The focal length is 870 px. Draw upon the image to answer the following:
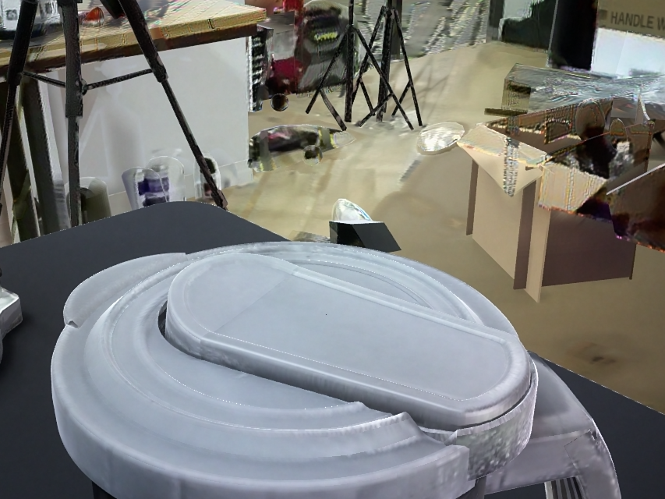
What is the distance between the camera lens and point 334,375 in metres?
0.143

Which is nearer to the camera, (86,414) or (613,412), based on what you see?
(86,414)

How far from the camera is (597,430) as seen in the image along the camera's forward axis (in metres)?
0.182

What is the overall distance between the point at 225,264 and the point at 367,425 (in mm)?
54

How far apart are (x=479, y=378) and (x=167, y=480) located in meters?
0.053

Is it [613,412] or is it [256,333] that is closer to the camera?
[256,333]

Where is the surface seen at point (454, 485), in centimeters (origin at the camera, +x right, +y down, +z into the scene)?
(1.9, 3.7, 13.7)

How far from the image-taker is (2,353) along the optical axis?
599mm

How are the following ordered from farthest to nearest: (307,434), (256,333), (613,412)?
(613,412)
(256,333)
(307,434)

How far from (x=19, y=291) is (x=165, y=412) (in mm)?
589

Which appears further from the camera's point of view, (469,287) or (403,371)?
(469,287)

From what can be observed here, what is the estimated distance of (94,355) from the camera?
15.3 centimetres

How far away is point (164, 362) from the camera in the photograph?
0.497 feet

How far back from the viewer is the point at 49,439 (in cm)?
51.2

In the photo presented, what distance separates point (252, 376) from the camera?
14.8 cm

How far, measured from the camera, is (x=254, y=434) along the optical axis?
13.2 centimetres

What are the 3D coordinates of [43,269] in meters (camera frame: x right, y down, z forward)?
(-0.240, 0.017, 0.721)

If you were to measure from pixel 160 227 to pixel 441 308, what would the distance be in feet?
2.166

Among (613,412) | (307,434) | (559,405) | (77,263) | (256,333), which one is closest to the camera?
(307,434)

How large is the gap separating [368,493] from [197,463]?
26 mm

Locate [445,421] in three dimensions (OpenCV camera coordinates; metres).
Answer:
(0.018, 0.027, 0.137)

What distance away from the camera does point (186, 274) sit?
0.552ft
